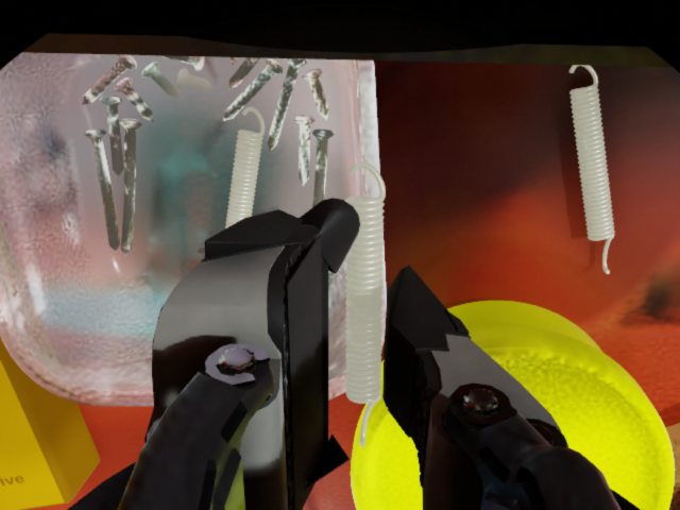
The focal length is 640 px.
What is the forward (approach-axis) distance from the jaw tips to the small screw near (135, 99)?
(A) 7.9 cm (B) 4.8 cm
(A) 7.9 cm
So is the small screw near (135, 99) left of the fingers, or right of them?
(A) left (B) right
(A) left
